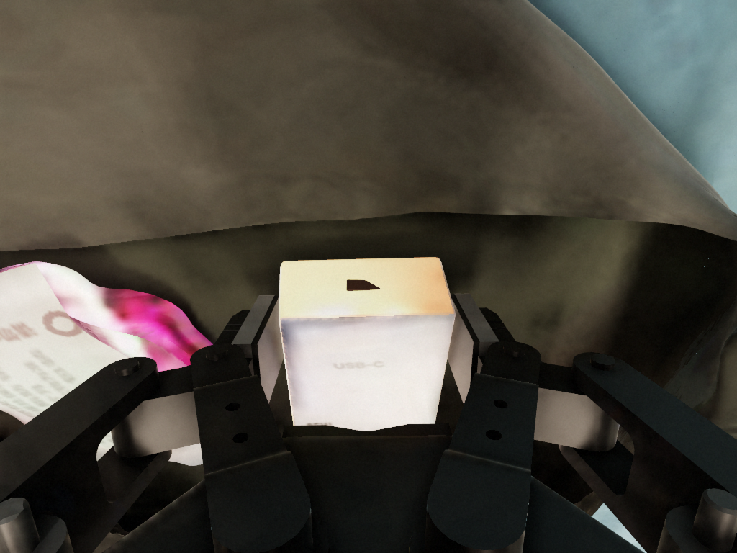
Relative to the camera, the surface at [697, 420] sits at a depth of 8.5 centimetres.
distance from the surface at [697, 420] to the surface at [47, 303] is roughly 16.6 centimetres
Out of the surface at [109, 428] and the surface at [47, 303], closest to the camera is the surface at [109, 428].
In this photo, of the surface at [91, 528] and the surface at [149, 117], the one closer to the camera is the surface at [91, 528].
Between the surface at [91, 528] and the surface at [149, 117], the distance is 9.6 centimetres.
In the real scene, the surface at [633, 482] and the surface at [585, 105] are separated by 8.0 centimetres, point to point.
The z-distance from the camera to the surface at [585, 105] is 10.6 centimetres.
